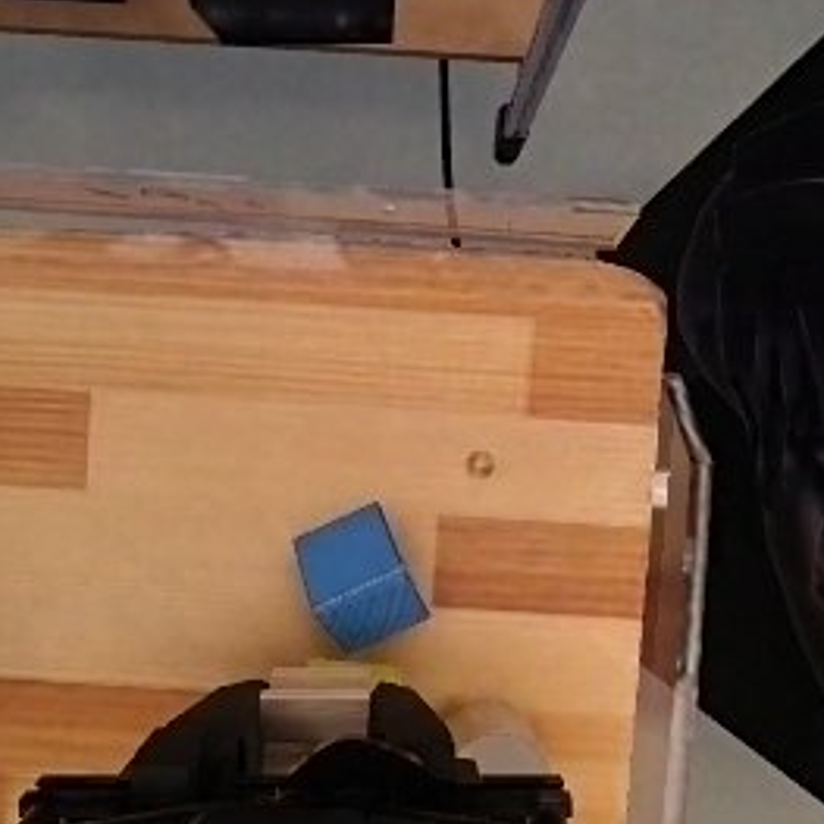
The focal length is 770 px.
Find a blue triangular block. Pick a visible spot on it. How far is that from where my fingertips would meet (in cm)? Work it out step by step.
Where the fingertips would meet: at (321, 721), depth ≈ 18.6 cm
Blue triangular block: at (349, 562), depth ≈ 22.2 cm
Ahead = object depth - fingertip depth = 22.2 - 18.6 = 3.6 cm
Right of the fingertips ≈ 0.5 cm
Down from the fingertips ≈ -3.4 cm
Distance = √(ahead² + right² + down²) = √(3.6² + 0.5² + (-3.4)²) = 5.0 cm
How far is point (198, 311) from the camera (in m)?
0.233
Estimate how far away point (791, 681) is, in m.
0.441
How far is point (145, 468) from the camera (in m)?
0.235
